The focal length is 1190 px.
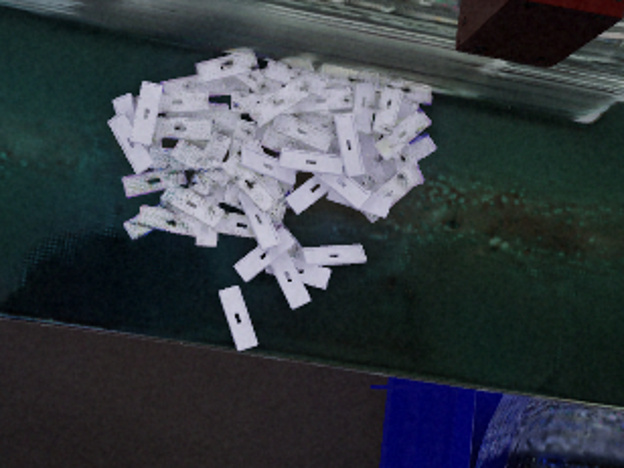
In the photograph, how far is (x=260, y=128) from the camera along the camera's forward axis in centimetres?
69.6

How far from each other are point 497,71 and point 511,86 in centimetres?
2.3

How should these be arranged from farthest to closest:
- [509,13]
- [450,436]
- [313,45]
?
1. [450,436]
2. [313,45]
3. [509,13]

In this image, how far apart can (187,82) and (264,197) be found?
82mm

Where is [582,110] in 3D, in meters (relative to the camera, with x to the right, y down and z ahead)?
(0.159, -0.073, 0.715)

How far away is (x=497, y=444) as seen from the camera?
4.489 feet

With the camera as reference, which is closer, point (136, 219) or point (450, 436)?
point (136, 219)

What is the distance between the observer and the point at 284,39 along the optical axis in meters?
0.671

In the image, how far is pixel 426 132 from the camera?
2.335ft

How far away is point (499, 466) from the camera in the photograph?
1.331 metres

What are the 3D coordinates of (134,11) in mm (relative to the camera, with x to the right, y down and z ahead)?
(-98, -124, 658)

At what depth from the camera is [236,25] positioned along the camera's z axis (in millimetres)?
650

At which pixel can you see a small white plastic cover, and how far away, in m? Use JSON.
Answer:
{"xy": [262, 201], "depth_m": 0.676}

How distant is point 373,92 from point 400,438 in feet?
2.456

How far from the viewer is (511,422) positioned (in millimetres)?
1347

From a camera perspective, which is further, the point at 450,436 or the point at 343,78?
the point at 450,436

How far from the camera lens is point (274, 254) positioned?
67.8 cm

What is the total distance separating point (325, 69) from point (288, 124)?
41mm
